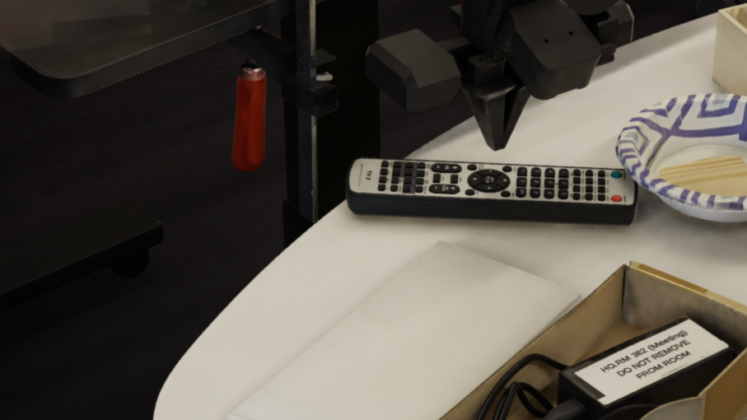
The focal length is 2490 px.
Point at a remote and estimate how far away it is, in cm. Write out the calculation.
Location: (524, 182)
Opposite edges: (346, 185), (637, 198)
Apparent size = √((637 − 346)² + (198 − 185)²) = 291 px
Actual size ≈ 20.4 cm
Depth = focal length × actual size ÷ apparent size = 2490 × 20.4 ÷ 291 = 174.6 cm
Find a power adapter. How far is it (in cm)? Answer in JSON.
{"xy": [653, 374], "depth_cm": 155.4}
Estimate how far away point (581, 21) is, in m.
1.642
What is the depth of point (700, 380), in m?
1.573
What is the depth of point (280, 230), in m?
3.095
